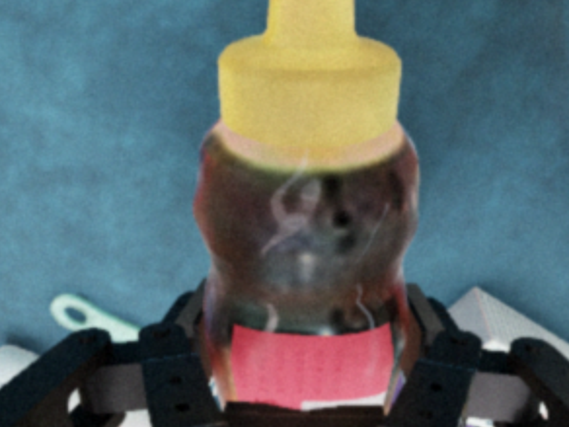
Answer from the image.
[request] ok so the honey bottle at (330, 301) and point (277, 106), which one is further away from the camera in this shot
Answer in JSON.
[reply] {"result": "honey bottle at (330, 301)"}
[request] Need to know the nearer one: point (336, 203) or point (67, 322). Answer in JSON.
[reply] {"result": "point (336, 203)"}
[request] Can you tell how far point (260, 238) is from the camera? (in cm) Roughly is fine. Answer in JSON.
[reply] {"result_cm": 10}
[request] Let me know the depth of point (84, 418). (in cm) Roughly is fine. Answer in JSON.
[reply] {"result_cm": 10}
